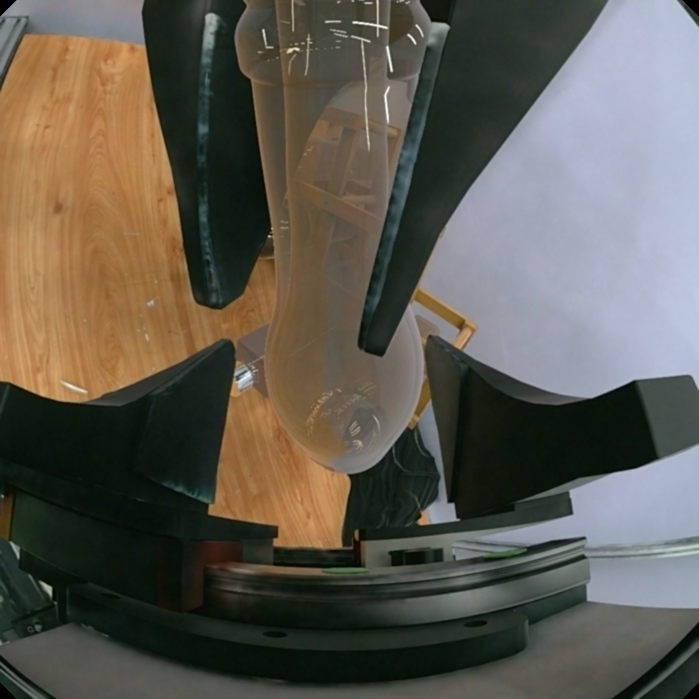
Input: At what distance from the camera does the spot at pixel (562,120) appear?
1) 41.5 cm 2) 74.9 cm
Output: 1)
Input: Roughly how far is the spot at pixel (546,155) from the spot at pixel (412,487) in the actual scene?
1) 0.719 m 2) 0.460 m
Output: 1)
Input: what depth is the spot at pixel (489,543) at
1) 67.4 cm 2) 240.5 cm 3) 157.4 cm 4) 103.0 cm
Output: 1)
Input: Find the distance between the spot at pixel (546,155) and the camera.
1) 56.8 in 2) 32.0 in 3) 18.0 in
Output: 3)
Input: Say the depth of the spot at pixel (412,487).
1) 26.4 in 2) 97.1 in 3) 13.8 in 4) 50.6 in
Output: 1)
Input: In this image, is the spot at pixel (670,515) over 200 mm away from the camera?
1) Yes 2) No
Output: 1)
